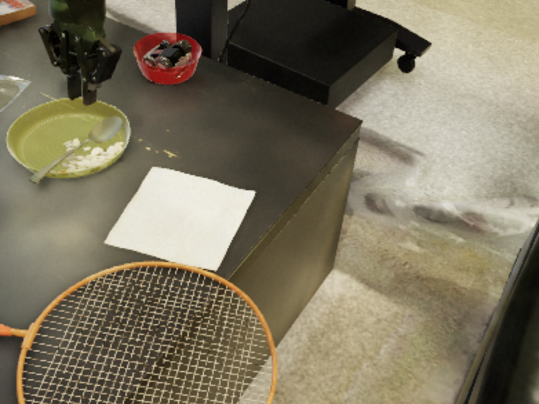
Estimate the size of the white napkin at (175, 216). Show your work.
Real size ≈ 16.4 cm
Opposite edges: (129, 204), (235, 232)
Size in the image = √((235 - 129)² + (232 - 204)²) = 110 px
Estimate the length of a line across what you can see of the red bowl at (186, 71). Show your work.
Real size ≈ 11.3 cm
Opposite edges: (136, 58), (199, 58)
Size in the image = 199 - 136 = 63 px
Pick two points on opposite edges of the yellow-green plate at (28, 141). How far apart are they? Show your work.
Real size ≈ 18.4 cm
Opposite edges: (6, 137), (129, 137)
Size in the image = 129 - 6 = 123 px
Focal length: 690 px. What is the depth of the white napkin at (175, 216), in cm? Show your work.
Depth = focal length · real size / size in the image = 690 · 16.4 / 110 = 102.9 cm
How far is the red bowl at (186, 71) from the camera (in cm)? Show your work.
Depth = focal length · real size / size in the image = 690 · 11.3 / 63 = 123.8 cm
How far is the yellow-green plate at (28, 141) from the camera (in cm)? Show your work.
Depth = focal length · real size / size in the image = 690 · 18.4 / 123 = 103.2 cm
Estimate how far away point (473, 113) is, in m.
1.958
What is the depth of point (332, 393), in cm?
125.0
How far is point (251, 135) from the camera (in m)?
1.149
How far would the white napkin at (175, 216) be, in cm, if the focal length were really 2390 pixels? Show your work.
Depth = focal length · real size / size in the image = 2390 · 16.4 / 110 = 356.3 cm
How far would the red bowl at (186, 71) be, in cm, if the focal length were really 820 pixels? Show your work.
Depth = focal length · real size / size in the image = 820 · 11.3 / 63 = 147.1 cm
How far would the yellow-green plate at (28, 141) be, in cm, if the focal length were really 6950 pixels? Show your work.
Depth = focal length · real size / size in the image = 6950 · 18.4 / 123 = 1039.7 cm
